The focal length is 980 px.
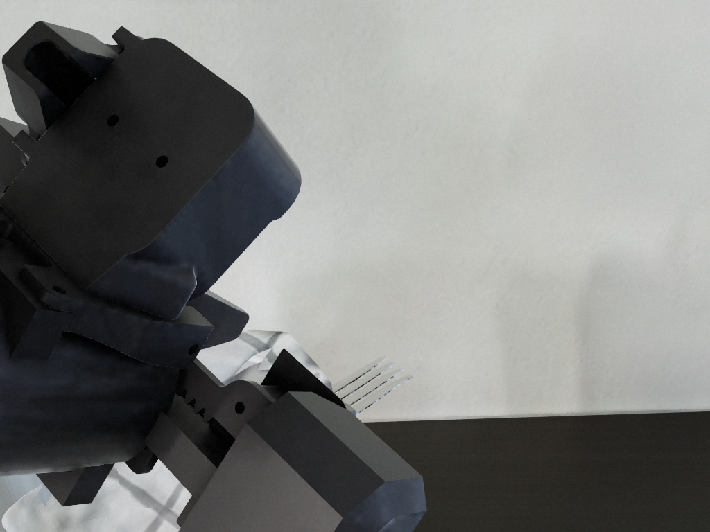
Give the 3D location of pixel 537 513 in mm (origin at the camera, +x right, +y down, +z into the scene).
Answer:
(93, 126, 501)

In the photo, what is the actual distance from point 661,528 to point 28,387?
0.37m

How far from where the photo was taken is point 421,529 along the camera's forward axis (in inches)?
19.33

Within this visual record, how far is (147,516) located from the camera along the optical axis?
0.40 meters

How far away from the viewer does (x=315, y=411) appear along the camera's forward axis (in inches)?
9.17

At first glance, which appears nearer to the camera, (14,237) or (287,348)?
(14,237)

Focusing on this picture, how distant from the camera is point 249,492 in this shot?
0.742ft

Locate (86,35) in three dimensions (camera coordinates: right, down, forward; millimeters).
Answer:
(-69, -59, 252)

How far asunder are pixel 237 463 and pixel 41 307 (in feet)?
0.19

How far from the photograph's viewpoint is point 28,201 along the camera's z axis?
0.767 ft

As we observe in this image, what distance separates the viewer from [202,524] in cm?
23.2

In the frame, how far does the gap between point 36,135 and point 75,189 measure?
0.093 ft

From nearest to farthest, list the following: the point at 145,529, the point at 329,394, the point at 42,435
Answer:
the point at 42,435 → the point at 329,394 → the point at 145,529

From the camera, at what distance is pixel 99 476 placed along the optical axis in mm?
254

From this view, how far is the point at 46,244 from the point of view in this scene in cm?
22.7

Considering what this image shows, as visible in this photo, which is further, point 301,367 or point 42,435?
point 301,367

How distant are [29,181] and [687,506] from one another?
0.40 metres

